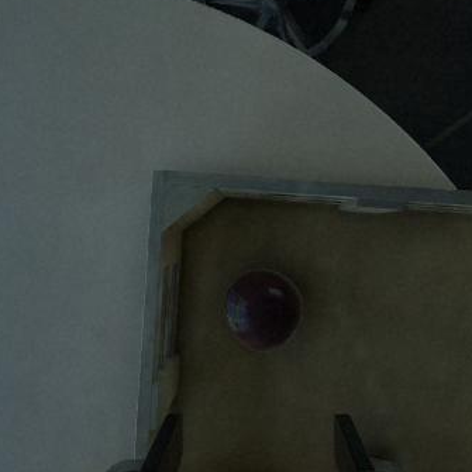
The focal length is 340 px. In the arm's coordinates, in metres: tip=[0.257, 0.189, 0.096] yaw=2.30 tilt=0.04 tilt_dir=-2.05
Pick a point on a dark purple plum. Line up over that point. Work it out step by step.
Dark purple plum: at (251, 299)
Going straight down, the gripper lands at: (261, 345)
Offset right in the image ≈ -0.005 m
Offset up in the image ≈ 0.046 m
Image right, in the arm's axes = (cos(yaw), sin(yaw)) = (cos(2.30), sin(2.30)) = (-0.666, 0.746)
Image up, in the arm's axes = (-sin(yaw), cos(yaw)) = (-0.746, -0.666)
Move = offset right · image right + offset up · image up = -0.005 · (-0.666, 0.746) + 0.046 · (-0.746, -0.666) = (-0.031, -0.034) m
Target = tip + move = (0.257, 0.189) + (-0.031, -0.034) = (0.226, 0.155) m
Distance to move = √((-0.031)² + (-0.034)²) = 0.046 m
Already lined up (within 0.02 m)? 0.046 ≥ 0.02, so no
